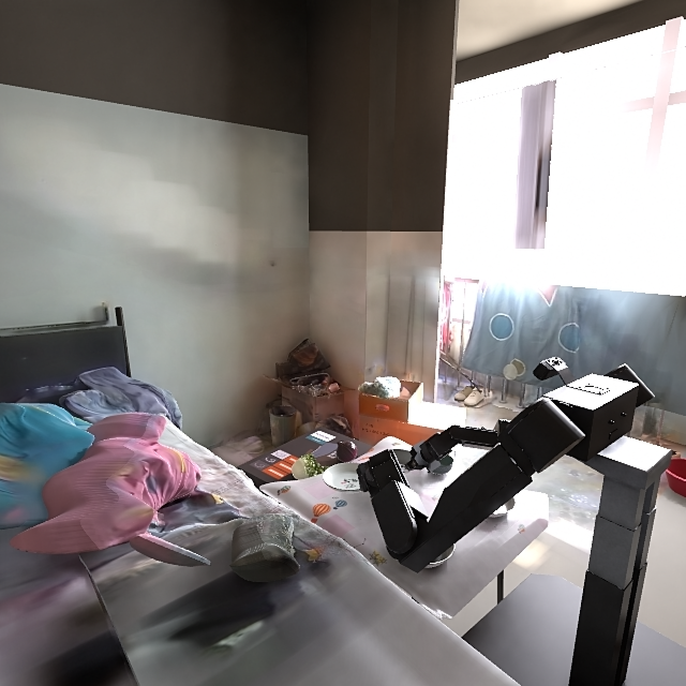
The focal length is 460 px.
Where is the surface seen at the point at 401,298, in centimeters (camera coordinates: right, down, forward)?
(37.6, -28.6, 293.1)

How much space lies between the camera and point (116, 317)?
7.613 feet

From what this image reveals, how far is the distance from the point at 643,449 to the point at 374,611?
702 millimetres

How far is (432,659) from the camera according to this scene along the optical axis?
919 millimetres

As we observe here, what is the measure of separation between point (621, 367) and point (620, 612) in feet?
1.844

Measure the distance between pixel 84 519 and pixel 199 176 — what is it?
2.014 metres

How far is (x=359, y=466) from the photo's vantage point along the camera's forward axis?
1.352 meters

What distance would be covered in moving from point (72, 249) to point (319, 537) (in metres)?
1.870

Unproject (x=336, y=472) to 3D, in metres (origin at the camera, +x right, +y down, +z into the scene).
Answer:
(-0.024, 0.439, 1.547)

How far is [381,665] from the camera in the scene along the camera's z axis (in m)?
0.912

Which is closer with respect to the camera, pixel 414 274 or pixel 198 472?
pixel 198 472

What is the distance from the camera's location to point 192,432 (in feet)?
9.232

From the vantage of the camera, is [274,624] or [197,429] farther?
[197,429]

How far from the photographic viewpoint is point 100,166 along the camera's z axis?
2.237 metres

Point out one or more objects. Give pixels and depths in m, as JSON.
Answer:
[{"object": "pink quilt", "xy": [104, 460], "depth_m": 1.272}, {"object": "green leafy vegetable", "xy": [306, 466], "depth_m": 1.760}, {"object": "pillow", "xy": [269, 532], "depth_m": 1.221}]

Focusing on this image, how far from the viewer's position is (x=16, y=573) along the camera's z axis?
1151 mm

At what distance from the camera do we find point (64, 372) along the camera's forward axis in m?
2.196

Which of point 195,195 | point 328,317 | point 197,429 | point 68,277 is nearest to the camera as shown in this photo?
point 68,277
